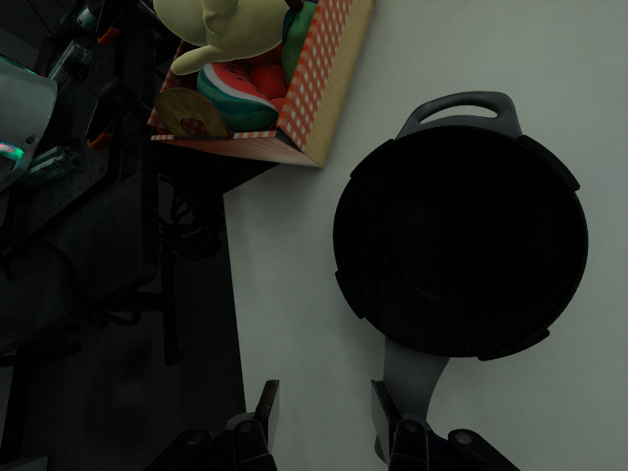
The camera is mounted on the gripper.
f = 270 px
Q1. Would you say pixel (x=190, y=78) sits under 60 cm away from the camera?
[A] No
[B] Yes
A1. [B] Yes

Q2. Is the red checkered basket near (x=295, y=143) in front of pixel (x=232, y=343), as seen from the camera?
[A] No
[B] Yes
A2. [B] Yes

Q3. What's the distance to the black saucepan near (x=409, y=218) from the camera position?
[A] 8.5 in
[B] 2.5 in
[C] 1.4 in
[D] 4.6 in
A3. [A] 8.5 in

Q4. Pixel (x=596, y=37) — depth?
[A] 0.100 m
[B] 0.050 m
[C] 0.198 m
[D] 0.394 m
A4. [C] 0.198 m

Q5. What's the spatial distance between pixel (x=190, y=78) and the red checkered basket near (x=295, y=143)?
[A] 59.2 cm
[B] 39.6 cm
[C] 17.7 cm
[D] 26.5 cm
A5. [C] 17.7 cm

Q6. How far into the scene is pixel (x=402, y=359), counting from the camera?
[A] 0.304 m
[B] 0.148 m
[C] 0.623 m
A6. [B] 0.148 m

